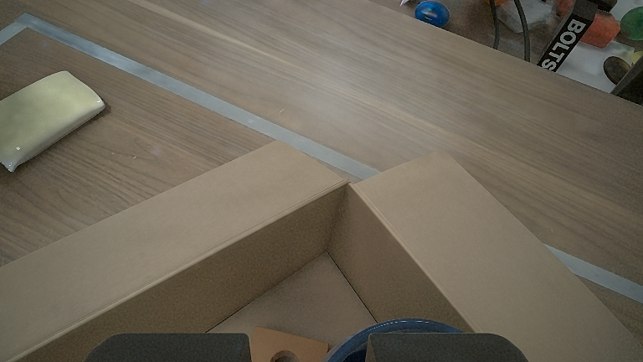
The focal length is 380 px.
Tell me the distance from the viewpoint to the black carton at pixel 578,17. 64.8 centimetres
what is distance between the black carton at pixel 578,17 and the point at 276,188 68.6 centimetres
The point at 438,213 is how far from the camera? 23.8 centimetres
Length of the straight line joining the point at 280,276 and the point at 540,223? 26.5 centimetres
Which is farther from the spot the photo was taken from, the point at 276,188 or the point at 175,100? The point at 175,100
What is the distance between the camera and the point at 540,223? 37.9 centimetres
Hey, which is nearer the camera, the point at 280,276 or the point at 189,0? The point at 280,276
